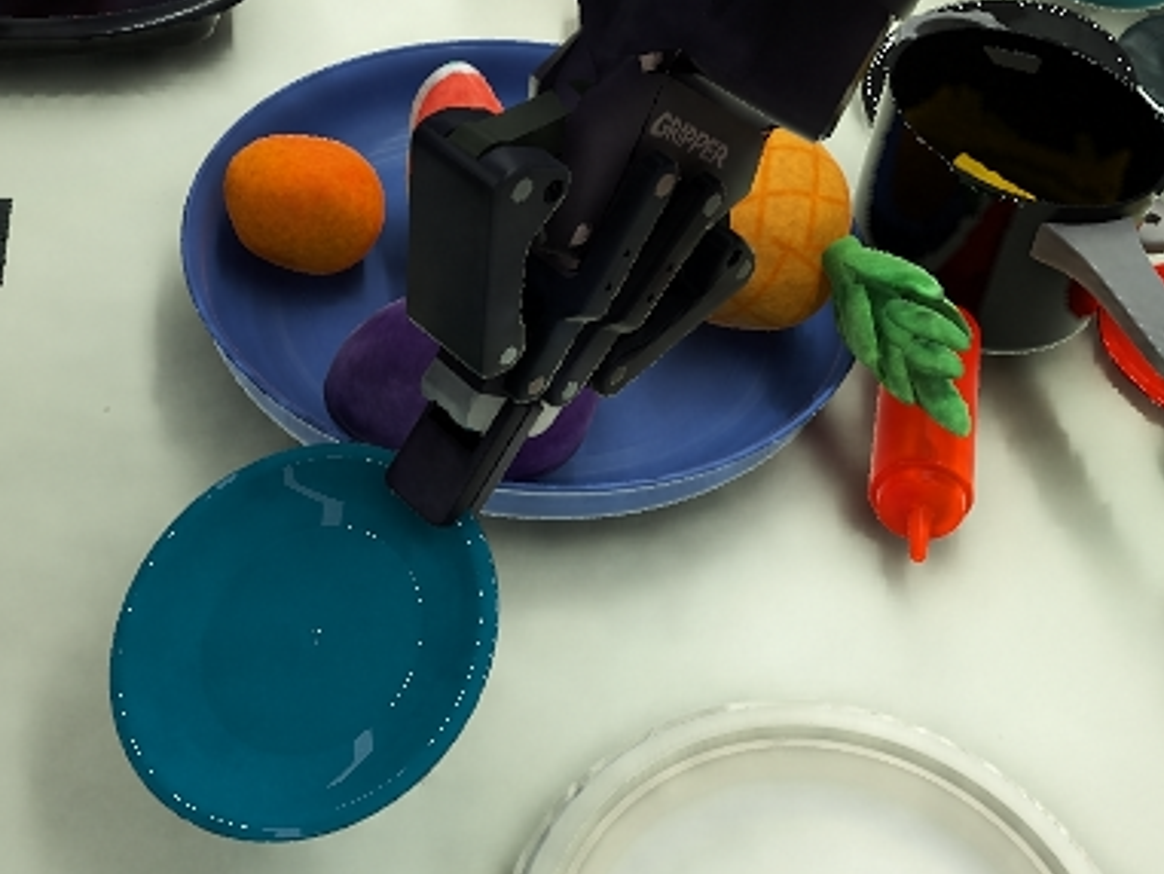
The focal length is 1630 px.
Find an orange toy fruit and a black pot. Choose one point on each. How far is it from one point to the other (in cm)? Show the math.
Orange toy fruit: pixel (319, 212), depth: about 57.7 cm
Black pot: pixel (948, 96), depth: about 67.5 cm
Offset across the image: about 24.6 cm
Depth offset = 67.5 - 57.7 = 9.8 cm
Distance = sqrt(offset across the image^2 + depth offset^2) = sqrt(24.6^2 + 9.8^2) = 26.5 cm
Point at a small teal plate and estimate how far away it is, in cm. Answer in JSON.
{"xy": [294, 609], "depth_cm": 40.3}
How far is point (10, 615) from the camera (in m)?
0.485
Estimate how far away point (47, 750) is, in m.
0.455
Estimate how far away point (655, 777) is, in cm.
46.2
